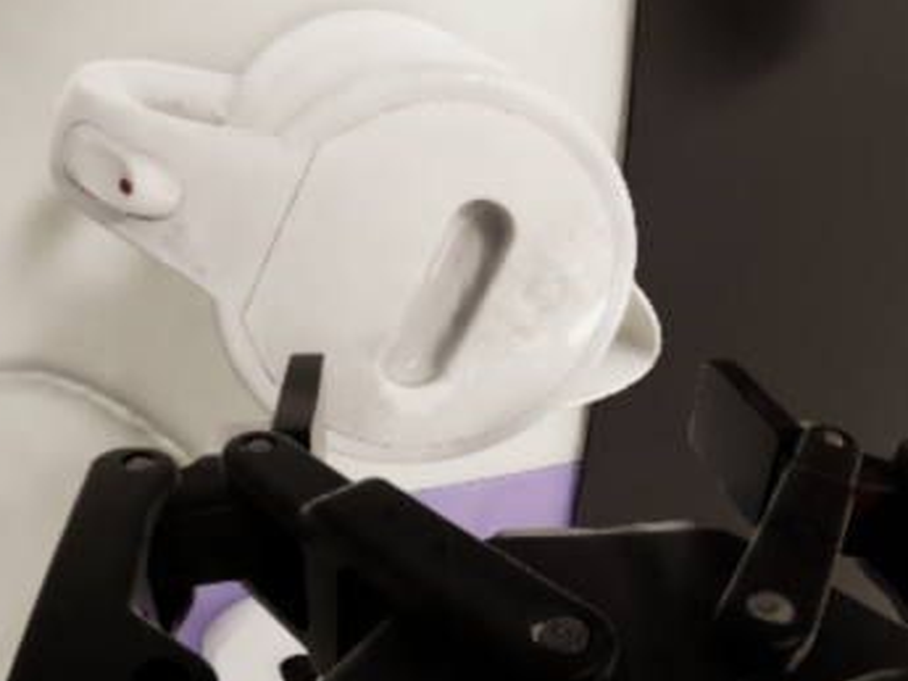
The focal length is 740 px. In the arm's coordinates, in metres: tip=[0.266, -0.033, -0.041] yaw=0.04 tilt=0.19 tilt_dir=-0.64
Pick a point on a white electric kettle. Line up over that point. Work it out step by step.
White electric kettle: at (440, 219)
Where the gripper would land: (465, 297)
Offset right in the image: about -0.011 m
Offset up in the image: about 0.027 m
Image right, in the arm's axes = (cos(yaw), sin(yaw)) = (cos(0.04), sin(0.04)) = (0.999, 0.040)
Image up, in the arm's axes = (-sin(yaw), cos(yaw)) = (-0.040, 0.999)
Move = offset right * image right + offset up * image up = -0.011 * (0.999, 0.040) + 0.027 * (-0.040, 0.999) = (-0.012, 0.027) m
Goal = tip + move = (0.266, -0.033) + (-0.012, 0.027) = (0.254, -0.006) m
Distance to move = sqrt((-0.012)^2 + 0.027^2) = 0.030 m
Already lined up (within 0.02 m)? 0.030 >= 0.02, so no
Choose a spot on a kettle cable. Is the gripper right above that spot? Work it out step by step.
Kettle cable: at (1, 377)
Where the gripper would land: (465, 297)
Offset right in the image: about -0.203 m
Offset up in the image: about -0.102 m
Image right, in the arm's axes = (cos(yaw), sin(yaw)) = (cos(0.04), sin(0.04)) = (0.999, 0.040)
Image up, in the arm's axes = (-sin(yaw), cos(yaw)) = (-0.040, 0.999)
Move = offset right * image right + offset up * image up = -0.203 * (0.999, 0.040) + (-0.102) * (-0.040, 0.999) = (-0.199, -0.110) m
Goal = tip + move = (0.266, -0.033) + (-0.199, -0.110) = (0.067, -0.143) m
Distance to move = sqrt((-0.199)^2 + (-0.110)^2) = 0.227 m
Lined up (within 0.02 m)? 0.227 >= 0.02, so no
